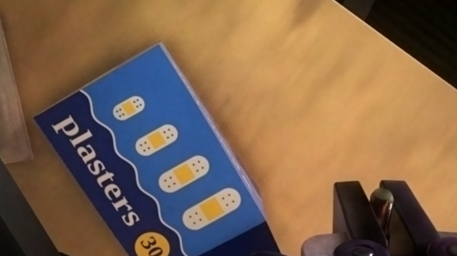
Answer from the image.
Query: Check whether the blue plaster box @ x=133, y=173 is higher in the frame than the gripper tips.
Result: yes
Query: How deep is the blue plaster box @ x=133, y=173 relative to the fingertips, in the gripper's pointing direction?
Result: around 11.9 centimetres
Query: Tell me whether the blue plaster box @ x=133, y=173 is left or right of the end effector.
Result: left
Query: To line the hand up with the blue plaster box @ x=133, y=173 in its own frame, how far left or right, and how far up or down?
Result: 9.2 centimetres to the left, 3.8 centimetres down
